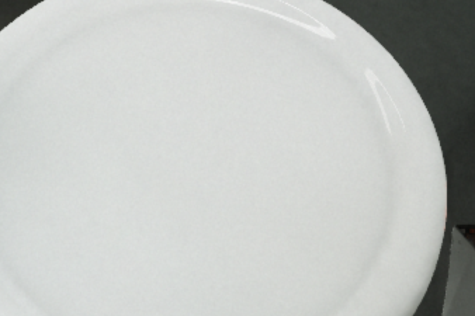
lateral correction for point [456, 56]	right
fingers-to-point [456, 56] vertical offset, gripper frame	up: 0.011m
